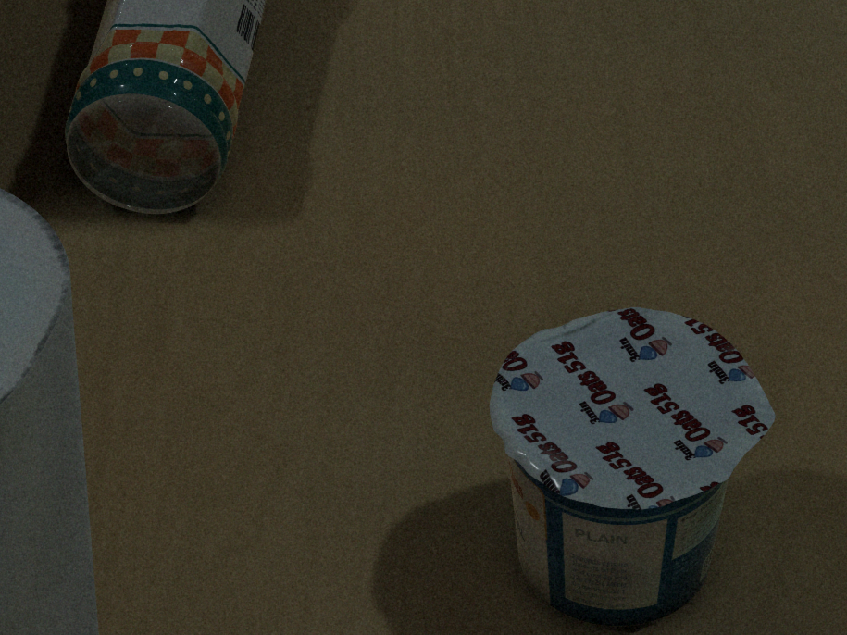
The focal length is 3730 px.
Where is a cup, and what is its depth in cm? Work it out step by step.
Pixel: (640, 498)
Edges: (611, 310), (672, 613)
Apparent size = √((672 − 611)² + (613 − 310)²) = 309 px
True size ≈ 11.4 cm
Depth = focal length × true size ÷ apparent size = 3730 × 11.4 ÷ 309 = 137.6 cm
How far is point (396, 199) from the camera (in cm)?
153.5
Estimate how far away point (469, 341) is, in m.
1.477
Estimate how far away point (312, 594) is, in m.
1.384
